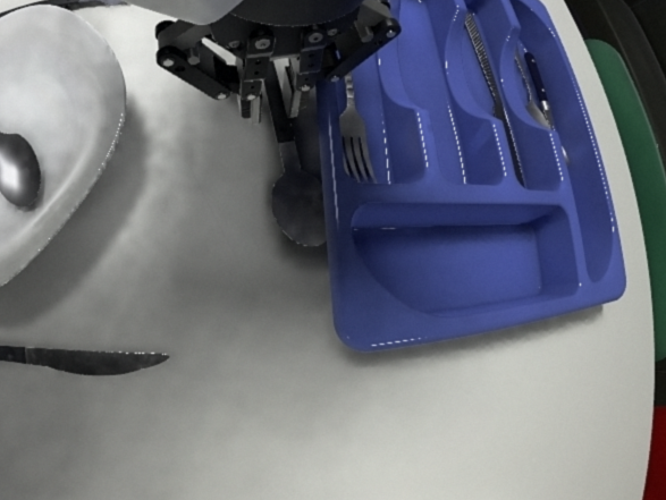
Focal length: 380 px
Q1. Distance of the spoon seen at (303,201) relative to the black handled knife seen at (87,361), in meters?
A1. 0.184

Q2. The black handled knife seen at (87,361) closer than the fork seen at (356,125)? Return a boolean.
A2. true

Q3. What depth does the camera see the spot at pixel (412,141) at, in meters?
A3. 0.247

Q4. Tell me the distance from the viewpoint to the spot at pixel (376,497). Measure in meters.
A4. 0.234

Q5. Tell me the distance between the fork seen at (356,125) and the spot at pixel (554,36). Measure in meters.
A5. 0.264

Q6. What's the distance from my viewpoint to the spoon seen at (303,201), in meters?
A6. 0.256

